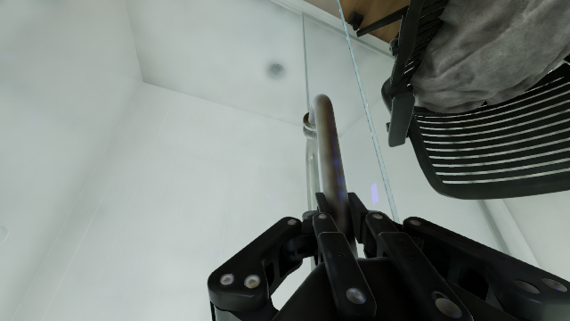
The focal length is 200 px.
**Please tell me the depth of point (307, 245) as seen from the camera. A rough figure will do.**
Roughly 12 cm

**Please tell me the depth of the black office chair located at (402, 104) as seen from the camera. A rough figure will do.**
Roughly 53 cm

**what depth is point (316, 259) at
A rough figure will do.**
Roughly 12 cm

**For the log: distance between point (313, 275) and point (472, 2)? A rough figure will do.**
Roughly 74 cm

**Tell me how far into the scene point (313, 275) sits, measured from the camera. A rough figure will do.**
Roughly 8 cm

